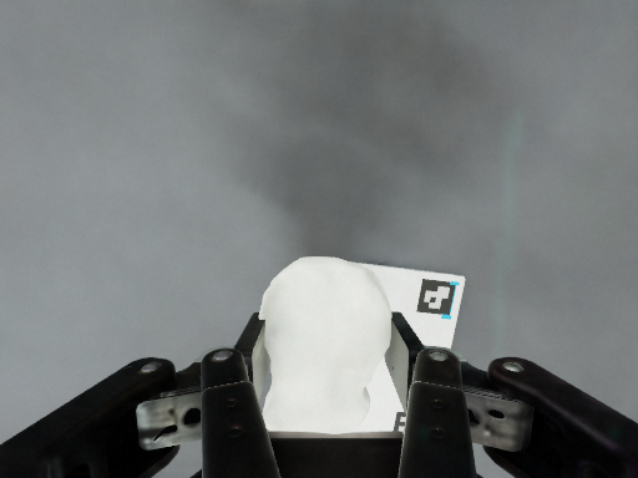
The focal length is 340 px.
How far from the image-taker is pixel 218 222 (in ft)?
0.638

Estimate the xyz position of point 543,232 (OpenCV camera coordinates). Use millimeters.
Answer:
(130, -4, 199)

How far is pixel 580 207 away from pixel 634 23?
9.8 cm

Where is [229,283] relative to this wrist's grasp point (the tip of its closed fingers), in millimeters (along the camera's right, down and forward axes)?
(-55, -14, 52)

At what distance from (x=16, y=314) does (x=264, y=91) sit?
194 millimetres

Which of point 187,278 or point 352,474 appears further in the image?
point 187,278

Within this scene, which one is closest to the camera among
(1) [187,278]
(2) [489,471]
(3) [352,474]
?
(3) [352,474]

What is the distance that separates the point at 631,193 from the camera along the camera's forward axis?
196 mm

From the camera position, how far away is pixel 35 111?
182 millimetres

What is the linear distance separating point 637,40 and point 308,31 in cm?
17.3

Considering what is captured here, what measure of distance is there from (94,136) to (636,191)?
0.995 ft

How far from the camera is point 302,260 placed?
0.424 ft

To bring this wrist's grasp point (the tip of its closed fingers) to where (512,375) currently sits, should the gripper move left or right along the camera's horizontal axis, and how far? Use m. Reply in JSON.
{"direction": "right", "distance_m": 0.047}

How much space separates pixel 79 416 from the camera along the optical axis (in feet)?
0.242

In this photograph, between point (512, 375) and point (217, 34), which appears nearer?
point (512, 375)

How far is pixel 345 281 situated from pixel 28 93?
0.195 m

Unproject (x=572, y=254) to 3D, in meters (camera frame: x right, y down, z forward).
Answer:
(0.149, 0.009, 0.201)

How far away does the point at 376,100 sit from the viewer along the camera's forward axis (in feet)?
0.605

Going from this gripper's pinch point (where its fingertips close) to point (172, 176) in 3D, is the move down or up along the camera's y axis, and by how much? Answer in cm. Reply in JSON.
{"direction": "up", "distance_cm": 7.5}

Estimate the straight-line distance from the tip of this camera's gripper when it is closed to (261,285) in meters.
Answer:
0.066

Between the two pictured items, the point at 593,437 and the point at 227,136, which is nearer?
the point at 593,437

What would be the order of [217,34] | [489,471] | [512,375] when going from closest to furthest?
[512,375] → [217,34] → [489,471]

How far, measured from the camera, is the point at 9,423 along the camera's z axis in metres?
0.214

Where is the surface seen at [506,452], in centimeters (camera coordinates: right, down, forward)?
(5.1, 5.8, 9.3)

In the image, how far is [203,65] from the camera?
0.590 feet

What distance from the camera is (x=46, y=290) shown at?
19.9cm

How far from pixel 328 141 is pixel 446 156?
66 millimetres
